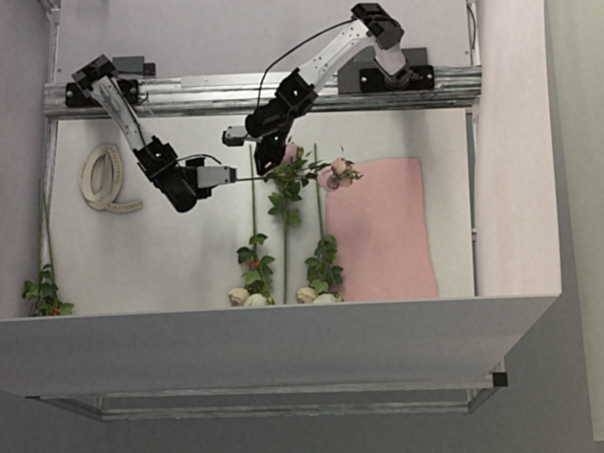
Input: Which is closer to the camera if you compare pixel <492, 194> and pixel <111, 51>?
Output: pixel <492, 194>
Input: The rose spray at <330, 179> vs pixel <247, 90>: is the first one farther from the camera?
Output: No.
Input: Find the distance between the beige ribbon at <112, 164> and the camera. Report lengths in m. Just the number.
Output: 2.51
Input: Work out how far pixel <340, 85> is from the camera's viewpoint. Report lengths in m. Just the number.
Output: 2.52
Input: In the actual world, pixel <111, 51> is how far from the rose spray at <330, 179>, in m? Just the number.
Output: 0.81
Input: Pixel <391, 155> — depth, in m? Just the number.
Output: 2.47
